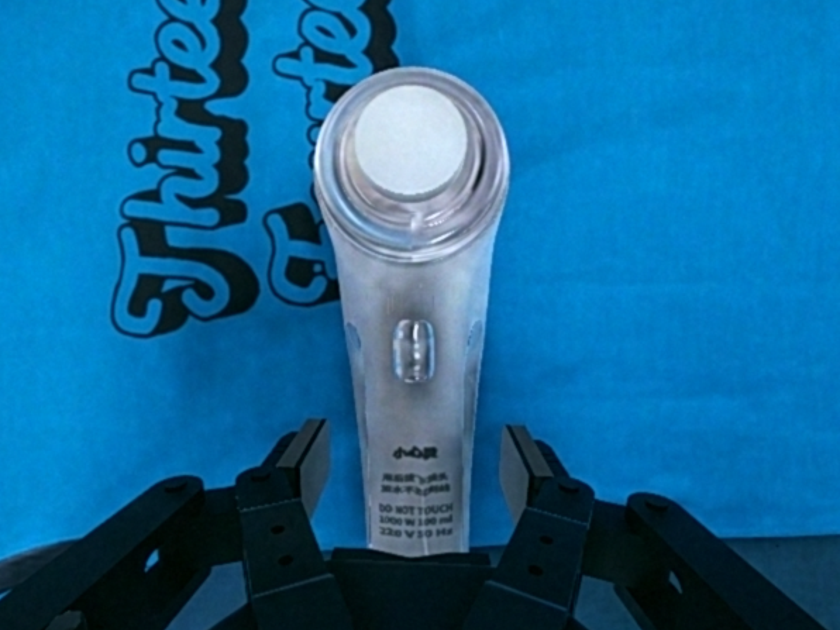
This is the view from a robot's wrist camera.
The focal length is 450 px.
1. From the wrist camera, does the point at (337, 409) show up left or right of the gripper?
Left.
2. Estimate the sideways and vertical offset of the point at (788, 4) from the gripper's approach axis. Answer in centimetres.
Right 17.3 cm; up 17.6 cm.
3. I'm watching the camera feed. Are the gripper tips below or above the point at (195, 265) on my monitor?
Below.
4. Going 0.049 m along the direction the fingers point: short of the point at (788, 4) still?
Yes.
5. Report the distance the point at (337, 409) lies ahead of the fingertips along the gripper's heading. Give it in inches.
Roughly 2.4 in.
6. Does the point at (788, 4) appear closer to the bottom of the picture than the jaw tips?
No.
